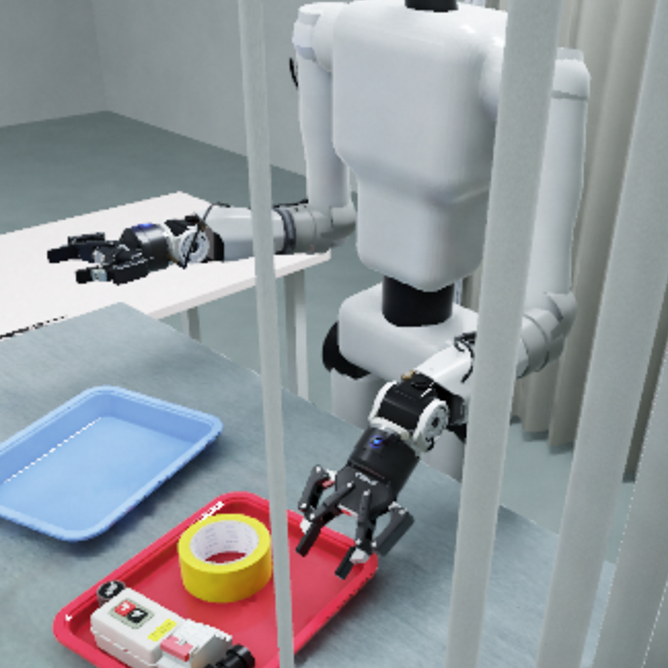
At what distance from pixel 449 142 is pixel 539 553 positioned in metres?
0.570

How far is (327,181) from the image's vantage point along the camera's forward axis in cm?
148.8

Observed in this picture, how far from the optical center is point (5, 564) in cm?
106.8

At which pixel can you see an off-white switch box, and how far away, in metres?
(136, 646), 0.878 metres

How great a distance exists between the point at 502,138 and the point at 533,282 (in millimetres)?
770

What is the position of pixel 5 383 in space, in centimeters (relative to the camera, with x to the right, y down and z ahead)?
(-54.9, 8.9, 147.5)

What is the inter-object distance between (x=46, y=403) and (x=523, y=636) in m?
0.869

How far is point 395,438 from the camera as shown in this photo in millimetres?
930

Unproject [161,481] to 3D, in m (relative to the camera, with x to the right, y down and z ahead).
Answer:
(-0.234, 0.205, 1.161)

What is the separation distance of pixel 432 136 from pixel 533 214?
865 mm

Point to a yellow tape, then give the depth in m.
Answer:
(237, 584), 0.981 m

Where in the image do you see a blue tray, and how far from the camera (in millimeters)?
[42,492], 1194 millimeters

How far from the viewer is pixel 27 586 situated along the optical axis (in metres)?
1.030

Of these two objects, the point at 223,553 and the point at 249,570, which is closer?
the point at 249,570

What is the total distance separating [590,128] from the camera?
7.236 ft

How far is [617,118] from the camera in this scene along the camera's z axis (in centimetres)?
211.6

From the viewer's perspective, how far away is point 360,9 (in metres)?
1.231

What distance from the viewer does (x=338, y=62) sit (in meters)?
1.267

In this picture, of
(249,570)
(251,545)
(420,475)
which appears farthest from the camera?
(420,475)

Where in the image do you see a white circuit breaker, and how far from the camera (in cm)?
(194, 638), 86.9 cm

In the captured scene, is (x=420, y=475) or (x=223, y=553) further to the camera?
(x=420, y=475)
